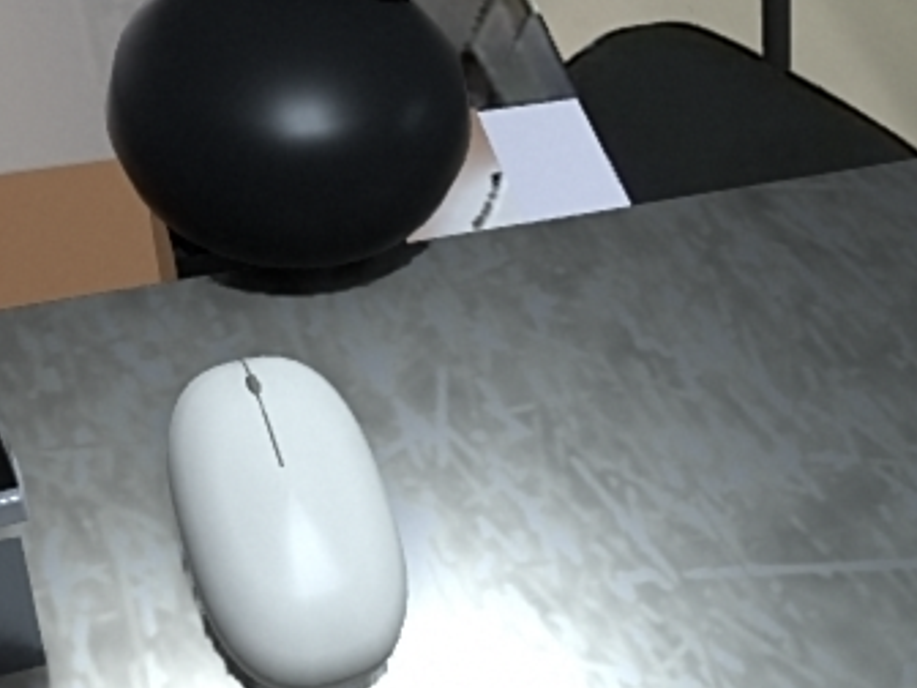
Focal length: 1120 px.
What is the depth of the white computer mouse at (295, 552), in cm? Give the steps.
Actual size ≈ 9.9 cm
Edge pixels: (232, 363), (340, 687)
Apparent size = √((340 − 232)² + (687 − 363)²) = 342 px
Distance from the camera = focal length × actual size / apparent size = 1120 × 9.9 / 342 = 32.4 cm
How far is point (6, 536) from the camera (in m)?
0.320
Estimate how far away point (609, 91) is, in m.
1.275
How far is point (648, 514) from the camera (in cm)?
34.7
